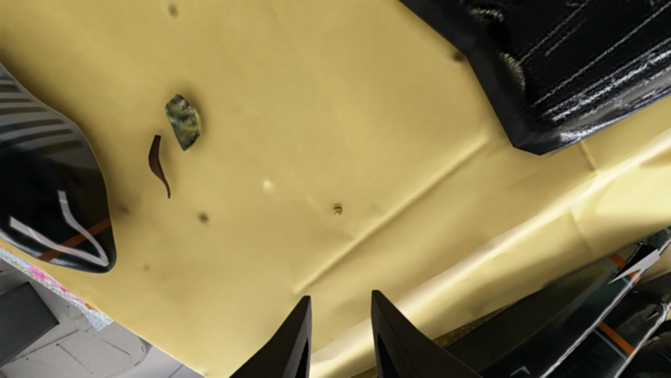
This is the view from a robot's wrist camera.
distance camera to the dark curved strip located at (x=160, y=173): 12.1 cm
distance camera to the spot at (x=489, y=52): 10.5 cm
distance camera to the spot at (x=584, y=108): 10.7 cm
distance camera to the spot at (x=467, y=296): 19.7 cm
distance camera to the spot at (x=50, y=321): 58.3 cm
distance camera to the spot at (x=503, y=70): 10.7 cm
